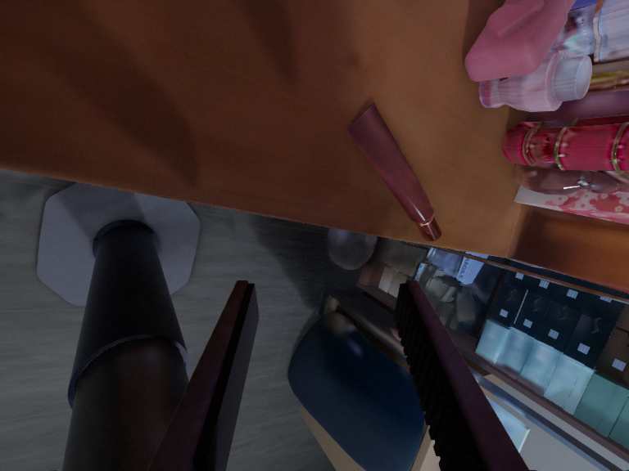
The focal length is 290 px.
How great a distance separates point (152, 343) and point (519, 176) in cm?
57.7

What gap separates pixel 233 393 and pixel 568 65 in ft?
0.895

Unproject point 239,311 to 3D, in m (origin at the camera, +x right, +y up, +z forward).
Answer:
(-0.027, -0.028, 0.105)

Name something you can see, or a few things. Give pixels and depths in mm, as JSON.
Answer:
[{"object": "pink lip gloss tube", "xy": [377, 151], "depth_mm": 190}, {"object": "pink segmented tube", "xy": [540, 145], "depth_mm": 259}, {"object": "pink container", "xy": [517, 24], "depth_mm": 190}]

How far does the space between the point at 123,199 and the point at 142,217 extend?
8.8 cm

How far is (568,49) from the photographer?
21.9cm

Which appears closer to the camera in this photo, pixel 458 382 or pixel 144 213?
pixel 458 382

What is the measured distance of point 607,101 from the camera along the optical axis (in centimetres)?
24.4

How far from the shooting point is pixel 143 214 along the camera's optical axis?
109.5 cm

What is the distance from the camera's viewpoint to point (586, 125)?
240mm

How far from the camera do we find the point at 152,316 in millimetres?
549

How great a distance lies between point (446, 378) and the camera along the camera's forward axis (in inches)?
3.25

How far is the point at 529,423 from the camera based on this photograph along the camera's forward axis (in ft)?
4.640

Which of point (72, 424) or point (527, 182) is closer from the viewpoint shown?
point (527, 182)

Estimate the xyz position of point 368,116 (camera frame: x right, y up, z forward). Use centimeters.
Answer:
(3.4, 7.6, 18.3)

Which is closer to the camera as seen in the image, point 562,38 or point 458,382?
point 458,382

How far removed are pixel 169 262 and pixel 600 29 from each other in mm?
1300

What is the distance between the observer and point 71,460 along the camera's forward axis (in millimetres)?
326
